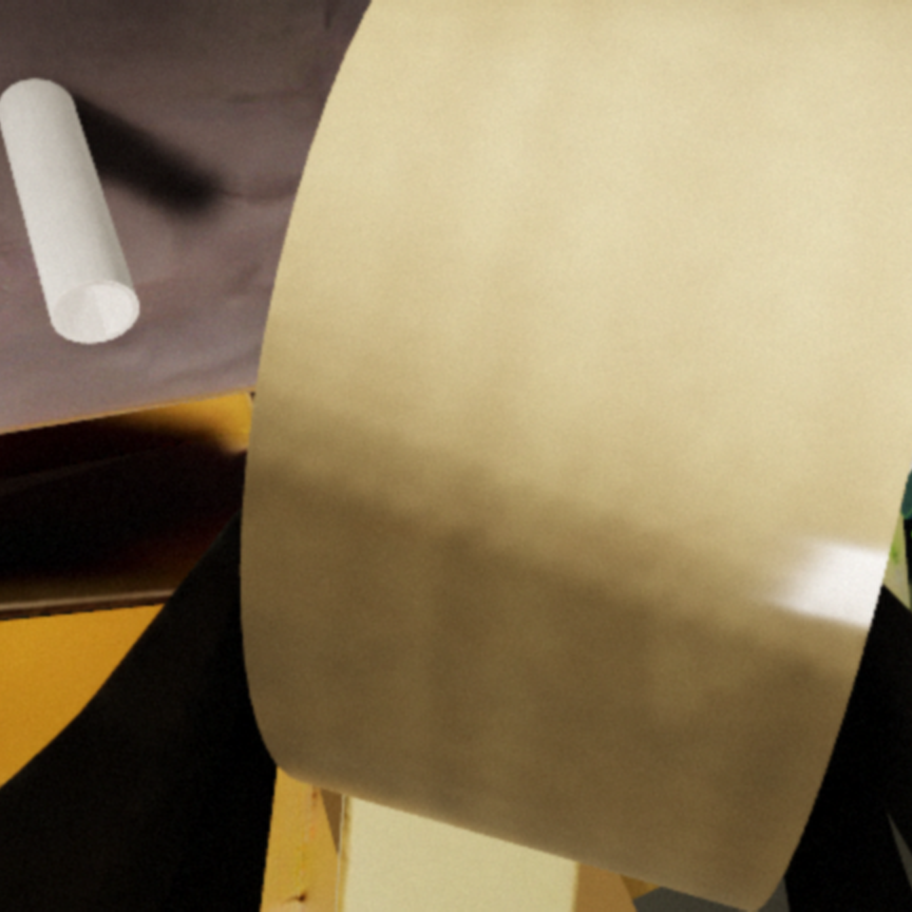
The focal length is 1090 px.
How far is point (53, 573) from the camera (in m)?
0.659
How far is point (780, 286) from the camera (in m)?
0.074
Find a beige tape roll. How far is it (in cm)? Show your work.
Position in the image: (514, 248)
Edges: (266, 328), (909, 466)
Span in pixels = √((909 - 266)² + (466 - 328)²) = 658 px
True span ≈ 4.6 cm
Distance = focal length · true span / span in pixels = 1090 · 4.6 / 658 = 7.6 cm
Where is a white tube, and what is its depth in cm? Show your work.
Position in the image: (85, 243)
Edges: (25, 222), (104, 198)
Span in pixels = √((104 - 25)² + (222 - 198)²) = 83 px
True span ≈ 2.7 cm
Distance = focal length · true span / span in pixels = 1090 · 2.7 / 83 = 35.5 cm
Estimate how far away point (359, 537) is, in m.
0.082
